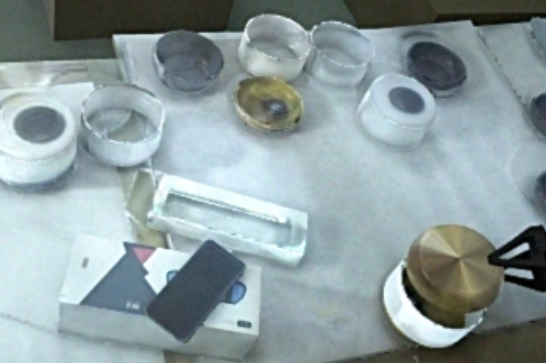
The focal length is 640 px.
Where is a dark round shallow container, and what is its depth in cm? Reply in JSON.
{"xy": [442, 64], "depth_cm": 149.9}
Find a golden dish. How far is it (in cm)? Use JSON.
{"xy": [270, 102], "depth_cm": 128.2}
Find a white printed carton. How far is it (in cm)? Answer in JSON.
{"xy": [100, 293], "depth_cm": 85.1}
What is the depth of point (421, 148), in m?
1.31
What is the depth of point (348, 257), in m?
1.10
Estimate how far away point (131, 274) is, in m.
0.88
